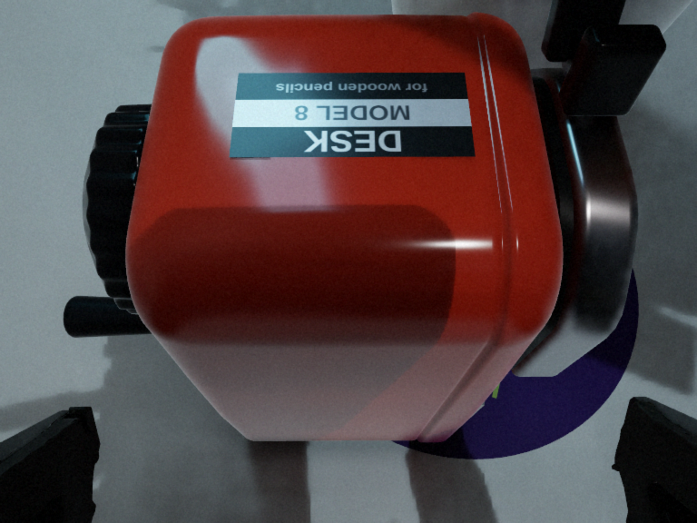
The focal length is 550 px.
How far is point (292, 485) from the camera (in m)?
0.167
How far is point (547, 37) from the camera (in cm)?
9.1
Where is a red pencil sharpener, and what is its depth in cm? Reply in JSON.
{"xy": [454, 254], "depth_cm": 7.4}
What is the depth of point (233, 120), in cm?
8.1
